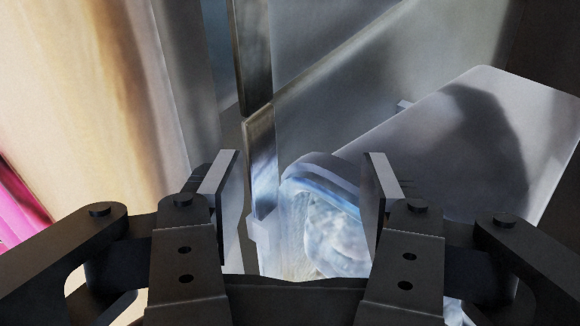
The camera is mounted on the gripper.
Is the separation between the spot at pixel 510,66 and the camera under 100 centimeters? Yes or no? Yes.
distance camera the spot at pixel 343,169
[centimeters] Approx. 24.4 centimeters.
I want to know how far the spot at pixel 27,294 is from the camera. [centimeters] Approx. 8.6 centimeters.
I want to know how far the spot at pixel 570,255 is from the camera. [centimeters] Approx. 9.5 centimeters.
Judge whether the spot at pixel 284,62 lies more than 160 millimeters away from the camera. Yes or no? Yes.
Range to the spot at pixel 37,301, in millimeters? Approx. 88 millimeters.
